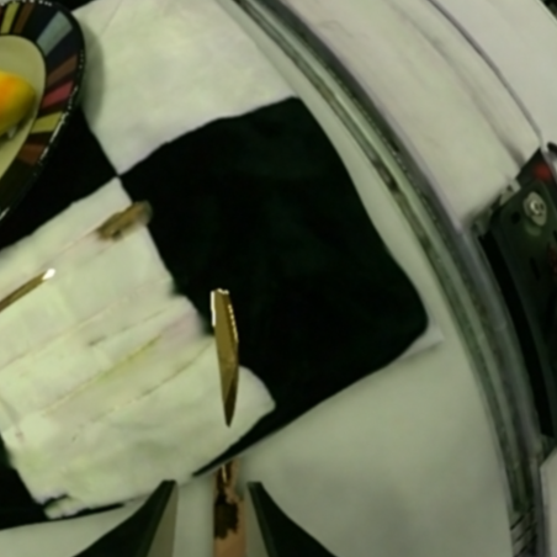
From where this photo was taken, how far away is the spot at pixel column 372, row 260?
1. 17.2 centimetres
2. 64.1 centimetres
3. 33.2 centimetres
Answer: 1
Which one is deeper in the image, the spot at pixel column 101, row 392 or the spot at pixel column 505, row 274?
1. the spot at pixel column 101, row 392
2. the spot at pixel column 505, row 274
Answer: 2
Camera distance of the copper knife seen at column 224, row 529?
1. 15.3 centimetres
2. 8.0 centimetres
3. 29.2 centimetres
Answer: 1
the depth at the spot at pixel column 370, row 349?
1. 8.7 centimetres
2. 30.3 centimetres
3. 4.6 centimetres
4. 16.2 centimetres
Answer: 4
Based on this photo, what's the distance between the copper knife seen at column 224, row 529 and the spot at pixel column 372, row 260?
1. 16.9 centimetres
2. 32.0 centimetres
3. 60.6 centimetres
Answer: 1
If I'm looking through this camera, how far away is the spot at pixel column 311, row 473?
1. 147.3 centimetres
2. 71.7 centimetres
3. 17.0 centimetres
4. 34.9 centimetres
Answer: 3
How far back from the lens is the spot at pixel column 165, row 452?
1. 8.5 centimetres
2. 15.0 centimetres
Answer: 2
